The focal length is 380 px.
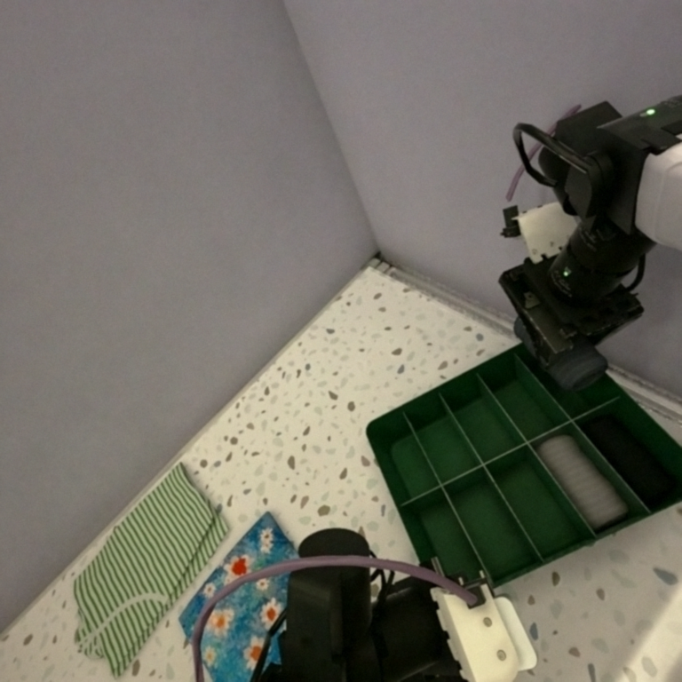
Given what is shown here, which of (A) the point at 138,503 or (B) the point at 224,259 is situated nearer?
(B) the point at 224,259

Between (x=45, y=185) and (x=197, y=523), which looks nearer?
(x=45, y=185)

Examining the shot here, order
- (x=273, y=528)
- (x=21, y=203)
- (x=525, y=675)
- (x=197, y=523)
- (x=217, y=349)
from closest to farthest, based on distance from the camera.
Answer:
(x=525, y=675), (x=21, y=203), (x=273, y=528), (x=197, y=523), (x=217, y=349)

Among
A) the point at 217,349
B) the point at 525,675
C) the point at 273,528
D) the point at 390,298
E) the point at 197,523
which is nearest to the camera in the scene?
the point at 525,675

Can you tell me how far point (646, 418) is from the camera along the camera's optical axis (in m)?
0.431

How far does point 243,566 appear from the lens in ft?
1.869

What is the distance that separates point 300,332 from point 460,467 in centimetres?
44.3

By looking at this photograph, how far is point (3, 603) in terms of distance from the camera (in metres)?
0.678

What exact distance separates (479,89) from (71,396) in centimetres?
70.0

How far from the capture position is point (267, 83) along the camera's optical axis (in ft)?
1.838

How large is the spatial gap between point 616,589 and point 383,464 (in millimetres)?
291

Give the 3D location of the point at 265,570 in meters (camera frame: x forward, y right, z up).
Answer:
(0.226, -0.045, -0.137)

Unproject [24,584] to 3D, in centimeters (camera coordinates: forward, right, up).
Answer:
(68.9, -57.8, -44.5)

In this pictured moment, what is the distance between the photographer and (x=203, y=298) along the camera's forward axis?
66.0 centimetres

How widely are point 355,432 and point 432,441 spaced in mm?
131

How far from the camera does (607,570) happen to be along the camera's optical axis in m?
0.435

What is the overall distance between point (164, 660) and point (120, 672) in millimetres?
77

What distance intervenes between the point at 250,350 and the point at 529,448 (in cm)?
54.0

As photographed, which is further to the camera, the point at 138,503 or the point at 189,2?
the point at 138,503

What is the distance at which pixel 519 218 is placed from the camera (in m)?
0.400

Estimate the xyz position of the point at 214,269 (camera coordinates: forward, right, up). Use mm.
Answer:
(647, -217, 123)

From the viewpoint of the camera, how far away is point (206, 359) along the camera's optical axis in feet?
2.372

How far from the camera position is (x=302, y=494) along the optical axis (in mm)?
618
